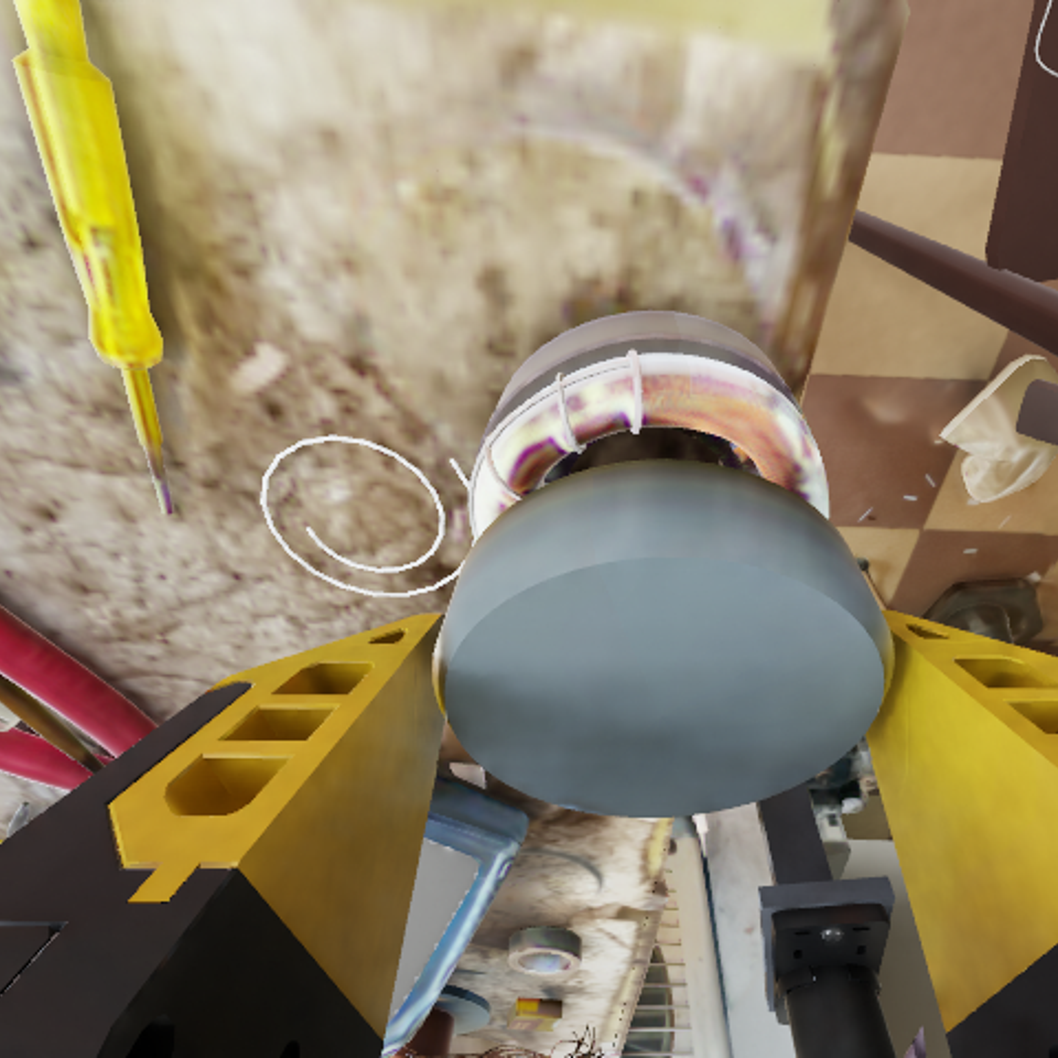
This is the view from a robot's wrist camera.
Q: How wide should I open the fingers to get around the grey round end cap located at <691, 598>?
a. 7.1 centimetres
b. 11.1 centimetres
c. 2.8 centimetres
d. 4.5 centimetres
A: a
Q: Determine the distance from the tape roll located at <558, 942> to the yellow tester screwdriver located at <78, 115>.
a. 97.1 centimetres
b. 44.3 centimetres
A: b
